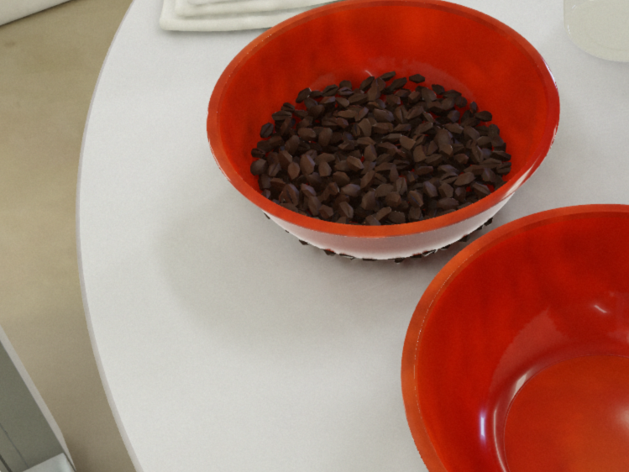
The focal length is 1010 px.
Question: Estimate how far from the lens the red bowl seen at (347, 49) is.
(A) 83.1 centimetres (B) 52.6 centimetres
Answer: B

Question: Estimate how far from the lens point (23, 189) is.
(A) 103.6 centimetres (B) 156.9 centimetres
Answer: B

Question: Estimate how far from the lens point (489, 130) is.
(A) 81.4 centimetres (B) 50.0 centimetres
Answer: B

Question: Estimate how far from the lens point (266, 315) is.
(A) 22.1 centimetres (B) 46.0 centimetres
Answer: B

